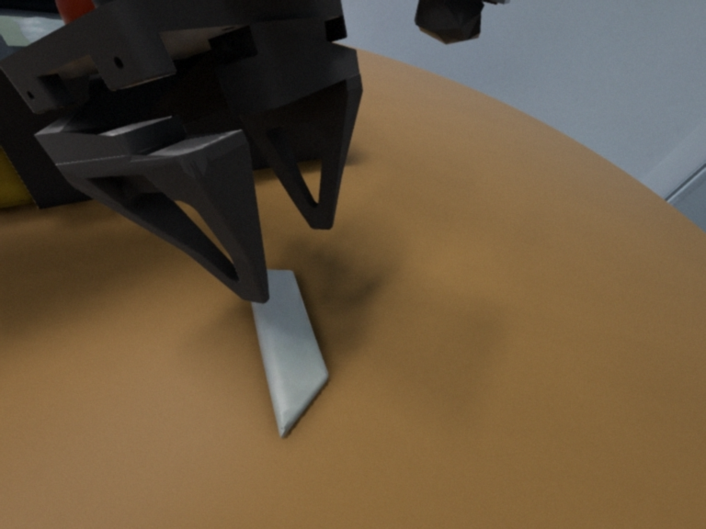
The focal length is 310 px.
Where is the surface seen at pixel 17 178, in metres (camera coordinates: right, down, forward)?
(-0.200, -0.051, 0.184)

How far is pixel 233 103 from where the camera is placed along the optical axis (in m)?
0.101

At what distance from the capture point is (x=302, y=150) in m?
0.302

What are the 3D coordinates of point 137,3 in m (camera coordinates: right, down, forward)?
(-0.043, -0.052, 0.061)

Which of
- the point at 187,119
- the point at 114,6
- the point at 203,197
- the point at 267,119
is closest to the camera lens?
the point at 114,6

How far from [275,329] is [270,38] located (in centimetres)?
13.2

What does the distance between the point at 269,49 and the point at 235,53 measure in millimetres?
11

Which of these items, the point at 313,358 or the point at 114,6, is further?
the point at 313,358

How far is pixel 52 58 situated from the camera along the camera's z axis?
75 millimetres

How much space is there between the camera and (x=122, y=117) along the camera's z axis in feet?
0.342

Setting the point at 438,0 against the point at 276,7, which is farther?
the point at 276,7

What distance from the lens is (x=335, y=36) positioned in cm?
13.4

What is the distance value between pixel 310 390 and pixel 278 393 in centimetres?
1.5

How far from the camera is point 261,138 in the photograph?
6.57 inches

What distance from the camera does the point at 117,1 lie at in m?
0.060

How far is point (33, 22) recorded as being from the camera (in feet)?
0.770

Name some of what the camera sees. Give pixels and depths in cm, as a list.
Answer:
- white slanted slab [282, 354]: 16.3 cm

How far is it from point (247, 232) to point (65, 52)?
59 mm
